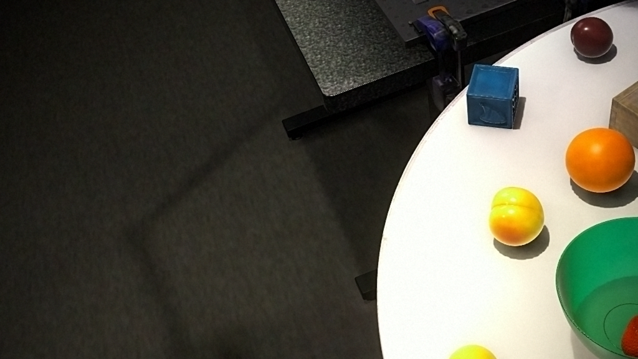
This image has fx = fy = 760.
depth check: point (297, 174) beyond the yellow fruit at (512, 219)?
Yes
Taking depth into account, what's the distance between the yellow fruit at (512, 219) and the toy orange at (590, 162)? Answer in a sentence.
A straight line from the yellow fruit at (512, 219) to the toy orange at (590, 162) would be 107 millimeters long.
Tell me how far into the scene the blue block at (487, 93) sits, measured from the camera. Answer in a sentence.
In this image, the depth of the blue block at (487, 93) is roughly 920 millimeters.
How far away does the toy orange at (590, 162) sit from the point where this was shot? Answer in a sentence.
The camera is separated from the toy orange at (590, 162) by 812 millimeters.
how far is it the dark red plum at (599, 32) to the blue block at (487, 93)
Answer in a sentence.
The straight-line distance between the dark red plum at (599, 32) and the blue block at (487, 93) is 174 millimeters.
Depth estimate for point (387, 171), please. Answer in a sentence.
Relative to the camera, point (387, 171) sits at a depth of 2338 millimeters.
